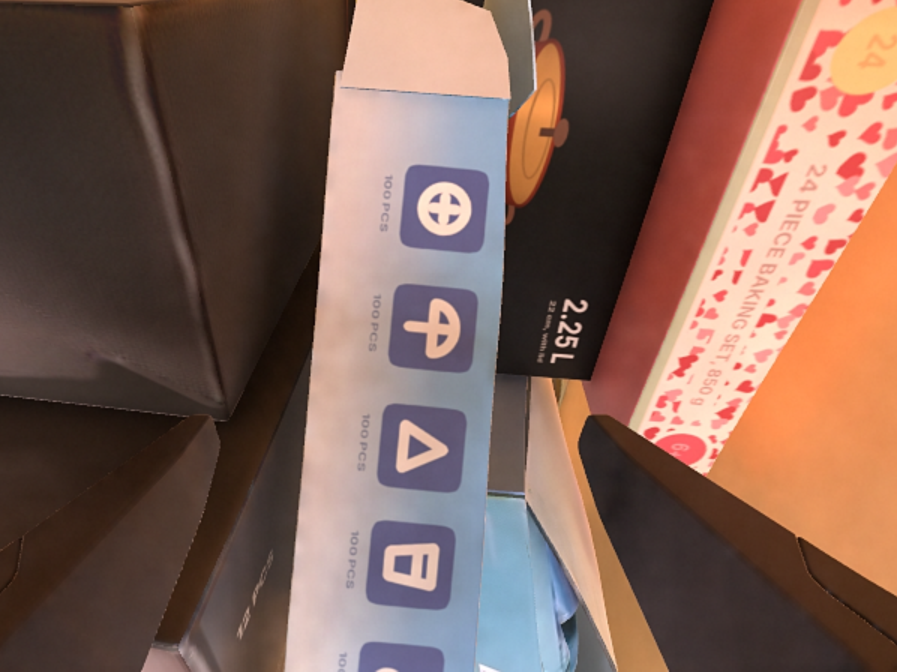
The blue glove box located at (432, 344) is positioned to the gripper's right.
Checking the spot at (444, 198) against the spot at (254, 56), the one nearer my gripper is the spot at (444, 198).
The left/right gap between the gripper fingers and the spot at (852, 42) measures seven inches right.
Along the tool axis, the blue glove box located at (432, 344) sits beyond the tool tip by two inches.
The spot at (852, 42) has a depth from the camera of seven inches.
